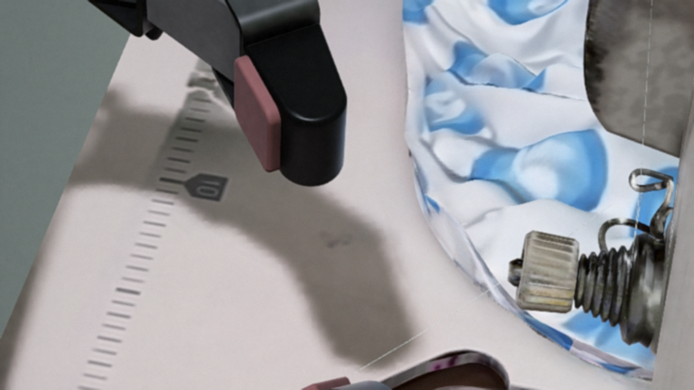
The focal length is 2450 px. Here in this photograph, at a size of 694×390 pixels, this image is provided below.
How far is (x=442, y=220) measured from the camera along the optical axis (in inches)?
27.45

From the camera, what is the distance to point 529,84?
727 millimetres

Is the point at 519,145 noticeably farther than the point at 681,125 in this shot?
Yes

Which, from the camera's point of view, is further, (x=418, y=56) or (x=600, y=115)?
(x=418, y=56)

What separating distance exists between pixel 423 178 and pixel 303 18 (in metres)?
0.16

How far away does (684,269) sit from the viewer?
16.37 inches

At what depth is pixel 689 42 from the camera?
1.582ft

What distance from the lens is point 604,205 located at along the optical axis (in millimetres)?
694

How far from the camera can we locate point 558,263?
1.616ft

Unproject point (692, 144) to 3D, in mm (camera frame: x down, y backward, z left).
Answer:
(-9, -452, -64)

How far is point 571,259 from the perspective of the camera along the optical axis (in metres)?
0.49

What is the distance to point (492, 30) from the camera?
772 millimetres

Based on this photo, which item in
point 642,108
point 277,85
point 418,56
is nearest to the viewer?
point 642,108

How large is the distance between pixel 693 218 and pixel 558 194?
276 millimetres

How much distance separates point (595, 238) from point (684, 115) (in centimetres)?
19.1

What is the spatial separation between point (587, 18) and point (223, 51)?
0.12 meters

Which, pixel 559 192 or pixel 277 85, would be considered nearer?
pixel 277 85

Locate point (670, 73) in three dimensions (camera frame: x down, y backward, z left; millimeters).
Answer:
(-24, -488, -64)

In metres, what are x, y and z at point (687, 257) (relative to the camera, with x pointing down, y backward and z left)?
(0.011, -0.417, -0.058)

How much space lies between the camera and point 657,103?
1.618ft

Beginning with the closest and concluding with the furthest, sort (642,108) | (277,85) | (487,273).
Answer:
1. (642,108)
2. (277,85)
3. (487,273)

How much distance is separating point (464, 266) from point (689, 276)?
0.928ft

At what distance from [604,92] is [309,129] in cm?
7.9
